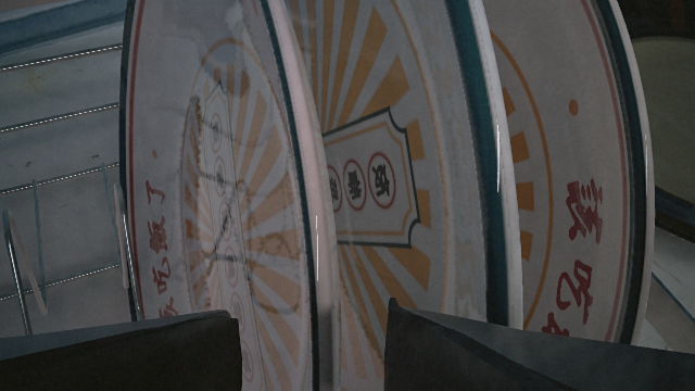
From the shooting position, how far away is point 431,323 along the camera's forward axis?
49 millimetres

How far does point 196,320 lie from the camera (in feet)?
0.195

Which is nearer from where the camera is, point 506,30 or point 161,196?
point 506,30

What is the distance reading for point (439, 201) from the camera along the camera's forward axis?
10.3 centimetres

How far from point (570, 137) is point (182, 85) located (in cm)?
12.5

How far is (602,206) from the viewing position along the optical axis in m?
0.107

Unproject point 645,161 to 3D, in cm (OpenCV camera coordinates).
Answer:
(4.7, -0.5, 9.0)

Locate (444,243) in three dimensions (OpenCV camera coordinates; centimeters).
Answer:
(1.8, 0.9, 10.3)

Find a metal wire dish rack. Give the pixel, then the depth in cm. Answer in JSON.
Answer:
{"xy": [121, 205], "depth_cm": 17.1}

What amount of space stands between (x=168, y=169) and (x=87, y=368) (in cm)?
18.2

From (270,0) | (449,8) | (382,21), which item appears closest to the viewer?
(449,8)

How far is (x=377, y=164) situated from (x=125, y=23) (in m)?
0.122

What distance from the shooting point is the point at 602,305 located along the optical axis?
0.106 metres

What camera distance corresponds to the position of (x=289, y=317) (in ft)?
0.403

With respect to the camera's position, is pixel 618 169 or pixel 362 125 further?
pixel 362 125

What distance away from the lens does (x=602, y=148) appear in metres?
0.105

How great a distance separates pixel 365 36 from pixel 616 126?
0.053m

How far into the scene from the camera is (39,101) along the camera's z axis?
0.340m
